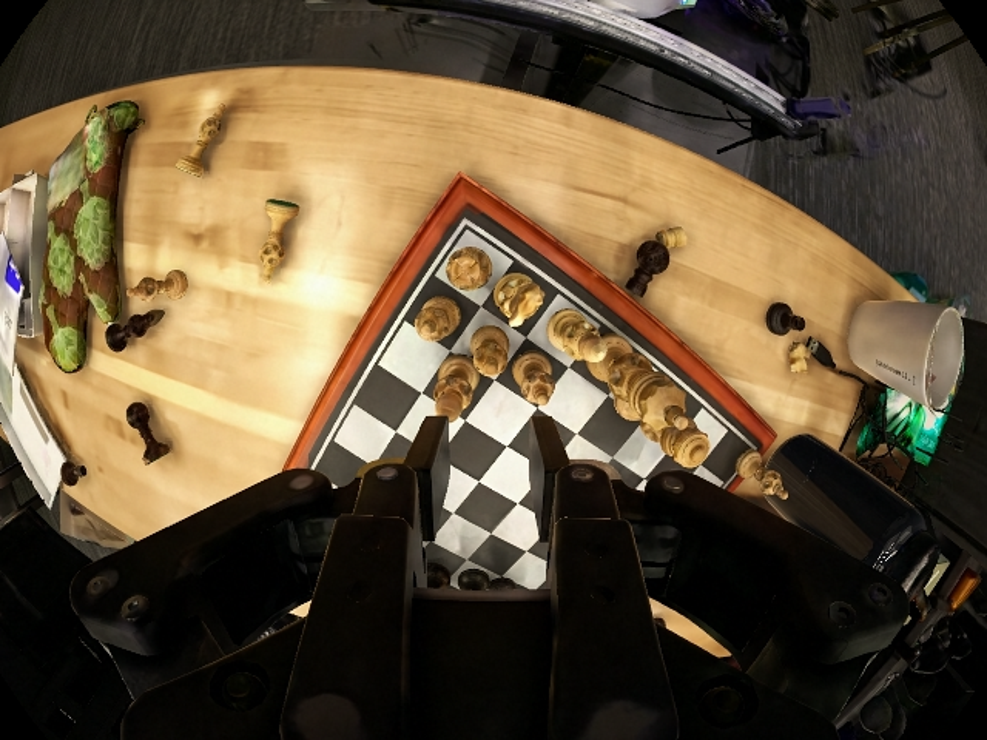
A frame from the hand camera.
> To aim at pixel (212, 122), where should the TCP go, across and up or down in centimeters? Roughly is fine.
Left by 24 centimetres; up by 20 centimetres.
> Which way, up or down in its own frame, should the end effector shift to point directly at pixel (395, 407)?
Down.
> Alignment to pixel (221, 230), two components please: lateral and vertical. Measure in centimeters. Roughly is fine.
Left by 24 centimetres; up by 10 centimetres.
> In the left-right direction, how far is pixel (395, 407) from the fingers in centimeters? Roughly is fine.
Left by 7 centimetres.
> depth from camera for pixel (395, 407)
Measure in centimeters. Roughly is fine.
30 centimetres.
